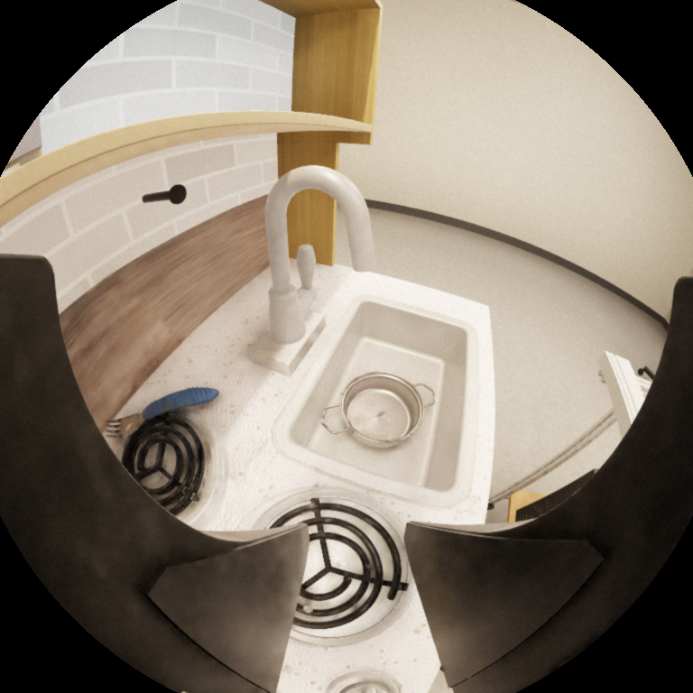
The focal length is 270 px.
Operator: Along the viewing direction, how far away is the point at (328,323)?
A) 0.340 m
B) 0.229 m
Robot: A)
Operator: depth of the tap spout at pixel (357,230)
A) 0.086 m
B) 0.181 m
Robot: B)
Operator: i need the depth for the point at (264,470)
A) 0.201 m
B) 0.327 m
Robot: A)
